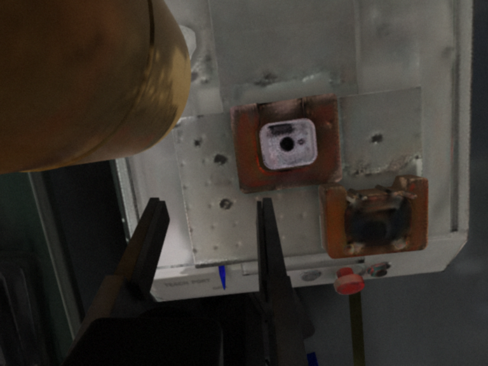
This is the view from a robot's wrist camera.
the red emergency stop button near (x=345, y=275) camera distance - 0.291 m.
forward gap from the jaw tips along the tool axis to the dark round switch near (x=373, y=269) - 0.075 m.
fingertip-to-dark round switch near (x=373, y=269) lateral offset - Right: 0.163 m.
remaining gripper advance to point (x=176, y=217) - 0.097 m.
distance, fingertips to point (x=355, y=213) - 0.133 m.
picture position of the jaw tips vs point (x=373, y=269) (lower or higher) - Higher.
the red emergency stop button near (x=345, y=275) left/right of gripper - Right.
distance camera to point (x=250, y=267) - 0.254 m.
